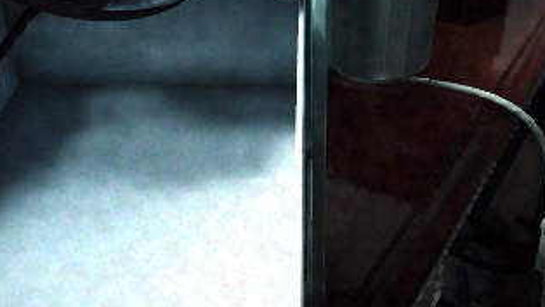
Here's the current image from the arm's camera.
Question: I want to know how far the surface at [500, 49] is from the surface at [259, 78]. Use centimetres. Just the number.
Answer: 23.2

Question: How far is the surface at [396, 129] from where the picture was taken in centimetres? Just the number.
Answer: 40.2

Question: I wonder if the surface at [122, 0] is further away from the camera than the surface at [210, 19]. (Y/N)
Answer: N

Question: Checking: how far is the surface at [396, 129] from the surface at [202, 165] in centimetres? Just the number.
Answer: 17.3

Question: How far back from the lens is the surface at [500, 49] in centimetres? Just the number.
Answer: 47.6

